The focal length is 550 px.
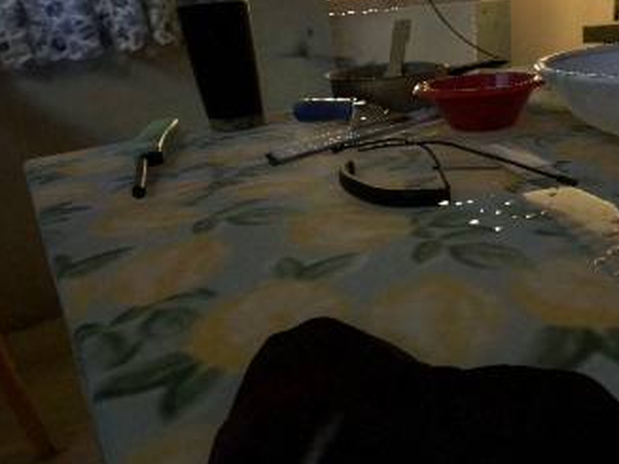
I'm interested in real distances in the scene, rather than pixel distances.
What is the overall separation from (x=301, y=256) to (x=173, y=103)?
155.3 cm

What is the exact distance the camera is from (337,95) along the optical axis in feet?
2.299

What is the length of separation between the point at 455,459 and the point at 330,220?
28.1cm

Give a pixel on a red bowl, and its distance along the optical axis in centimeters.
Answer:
(477, 97), 52.9 centimeters

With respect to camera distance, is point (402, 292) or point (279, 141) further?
point (279, 141)

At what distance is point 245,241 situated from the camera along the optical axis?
1.236ft

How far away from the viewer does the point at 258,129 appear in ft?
2.436

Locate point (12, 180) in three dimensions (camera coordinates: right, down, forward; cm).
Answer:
(-76.4, -14.3, 167.1)

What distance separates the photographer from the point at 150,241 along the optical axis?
15.99 inches

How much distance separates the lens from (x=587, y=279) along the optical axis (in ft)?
0.819

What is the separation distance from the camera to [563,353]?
0.205 meters

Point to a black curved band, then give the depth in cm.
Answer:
(428, 199), 37.7 cm

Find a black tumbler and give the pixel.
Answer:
(229,25)

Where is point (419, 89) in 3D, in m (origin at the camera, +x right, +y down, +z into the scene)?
(0.121, -0.153, 0.573)

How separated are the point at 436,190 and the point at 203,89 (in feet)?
1.459

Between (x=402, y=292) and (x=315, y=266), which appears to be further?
(x=315, y=266)

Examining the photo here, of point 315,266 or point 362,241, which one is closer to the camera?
point 315,266

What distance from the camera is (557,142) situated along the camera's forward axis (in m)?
0.481

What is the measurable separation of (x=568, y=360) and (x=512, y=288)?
0.200 feet

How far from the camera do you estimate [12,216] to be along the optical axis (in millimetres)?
1696
